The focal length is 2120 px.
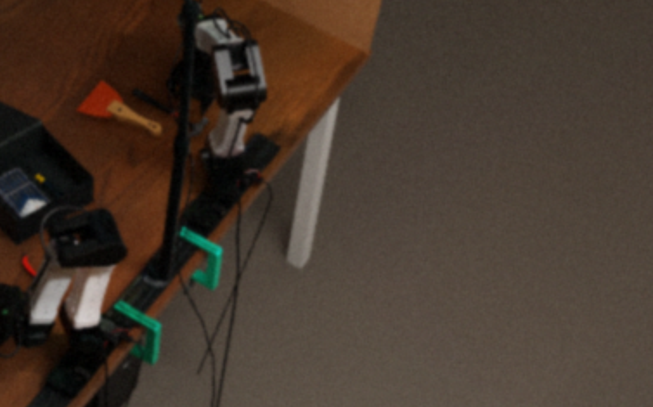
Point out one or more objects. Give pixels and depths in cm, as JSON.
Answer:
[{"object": "orange scraper", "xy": [99, 101], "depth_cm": 460.5}]

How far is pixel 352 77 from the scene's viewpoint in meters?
4.77

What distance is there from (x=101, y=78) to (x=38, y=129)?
25.9 cm

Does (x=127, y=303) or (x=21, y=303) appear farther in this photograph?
(x=127, y=303)

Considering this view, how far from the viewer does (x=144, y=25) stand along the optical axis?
477.9 cm

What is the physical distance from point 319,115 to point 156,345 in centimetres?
70.1

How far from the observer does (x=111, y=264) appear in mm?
3895

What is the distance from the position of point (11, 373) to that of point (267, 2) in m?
1.17

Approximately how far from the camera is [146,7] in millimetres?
4813

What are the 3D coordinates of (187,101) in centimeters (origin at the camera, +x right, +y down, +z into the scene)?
(-25.2, -18.6, 385.5)

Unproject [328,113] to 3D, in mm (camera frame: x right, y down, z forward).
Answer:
(4, -208, 4895)

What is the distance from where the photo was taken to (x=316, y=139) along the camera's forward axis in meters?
4.98

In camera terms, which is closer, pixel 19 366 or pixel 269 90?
pixel 19 366

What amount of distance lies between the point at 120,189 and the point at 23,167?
8.29 inches

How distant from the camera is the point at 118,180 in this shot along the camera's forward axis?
449.2 cm

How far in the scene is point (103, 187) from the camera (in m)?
4.47

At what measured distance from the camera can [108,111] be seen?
4.59 m
